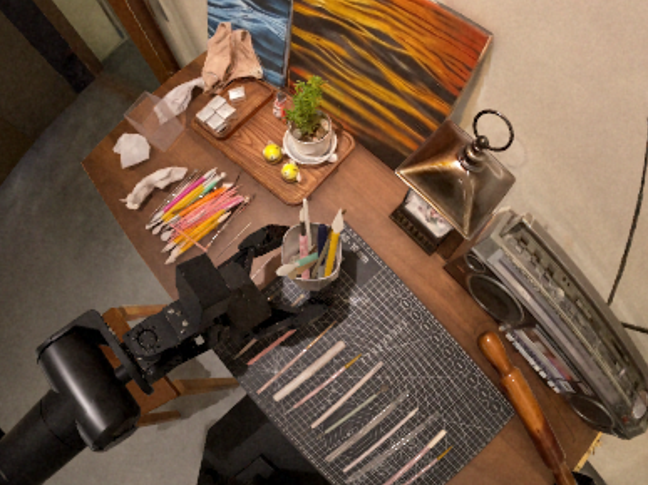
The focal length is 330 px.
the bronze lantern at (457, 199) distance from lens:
35.4 cm
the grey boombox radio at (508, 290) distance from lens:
38.4 cm
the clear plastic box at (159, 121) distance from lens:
53.0 cm
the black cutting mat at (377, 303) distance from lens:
50.1 cm
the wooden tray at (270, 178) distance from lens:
56.0 cm
